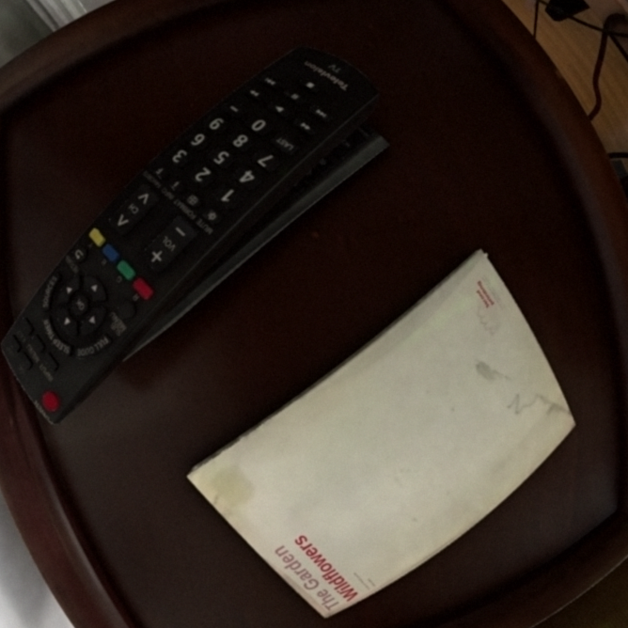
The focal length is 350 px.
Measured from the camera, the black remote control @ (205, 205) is 0.12 m away.
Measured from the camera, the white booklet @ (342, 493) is 0.16 m away.
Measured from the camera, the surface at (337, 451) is 0.16 m away.
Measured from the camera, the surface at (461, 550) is 0.17 m away.
